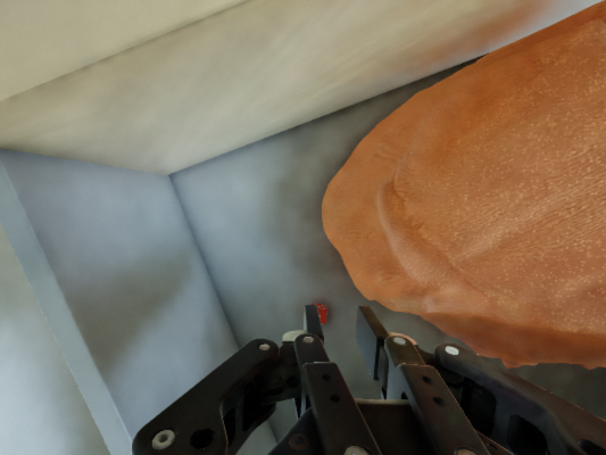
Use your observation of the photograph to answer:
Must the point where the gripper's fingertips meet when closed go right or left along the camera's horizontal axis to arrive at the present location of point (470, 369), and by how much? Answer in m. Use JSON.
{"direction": "right", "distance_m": 0.042}

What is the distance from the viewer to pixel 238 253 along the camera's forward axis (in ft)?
0.894

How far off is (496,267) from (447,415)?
0.119 meters

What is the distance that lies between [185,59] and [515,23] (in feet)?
0.767

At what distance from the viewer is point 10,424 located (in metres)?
0.165

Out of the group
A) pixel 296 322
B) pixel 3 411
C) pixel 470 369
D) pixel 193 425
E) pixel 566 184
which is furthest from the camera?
pixel 296 322

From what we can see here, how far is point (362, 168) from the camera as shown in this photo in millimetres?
217

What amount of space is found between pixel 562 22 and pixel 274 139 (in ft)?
0.681

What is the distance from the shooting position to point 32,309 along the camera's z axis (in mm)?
199

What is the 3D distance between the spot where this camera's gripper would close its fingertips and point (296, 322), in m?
0.128

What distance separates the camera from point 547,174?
0.143 m

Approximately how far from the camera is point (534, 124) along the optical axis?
147mm

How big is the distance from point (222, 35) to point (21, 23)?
0.058m

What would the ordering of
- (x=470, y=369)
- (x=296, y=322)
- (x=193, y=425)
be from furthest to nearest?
(x=296, y=322) → (x=470, y=369) → (x=193, y=425)

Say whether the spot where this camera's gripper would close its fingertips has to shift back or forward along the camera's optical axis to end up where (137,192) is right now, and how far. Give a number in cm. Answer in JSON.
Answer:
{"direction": "forward", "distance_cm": 3.4}

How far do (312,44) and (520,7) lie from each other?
0.148 metres

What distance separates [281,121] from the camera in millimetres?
226

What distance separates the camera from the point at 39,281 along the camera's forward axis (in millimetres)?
114

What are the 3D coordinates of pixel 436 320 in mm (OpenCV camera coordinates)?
(110, 77, 237)

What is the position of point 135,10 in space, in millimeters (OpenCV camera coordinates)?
(-50, -65, 81)

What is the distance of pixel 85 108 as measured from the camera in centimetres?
10.7

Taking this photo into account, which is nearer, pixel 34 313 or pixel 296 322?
pixel 34 313

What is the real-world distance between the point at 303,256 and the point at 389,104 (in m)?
0.164

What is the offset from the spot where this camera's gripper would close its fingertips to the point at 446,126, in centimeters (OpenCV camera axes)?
(7.4, -12.1, 2.1)

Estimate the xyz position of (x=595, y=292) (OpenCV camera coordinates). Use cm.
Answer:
(14.9, 3.3, 15.0)

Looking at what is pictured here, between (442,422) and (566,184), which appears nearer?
(442,422)

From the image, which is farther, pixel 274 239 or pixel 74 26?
pixel 274 239
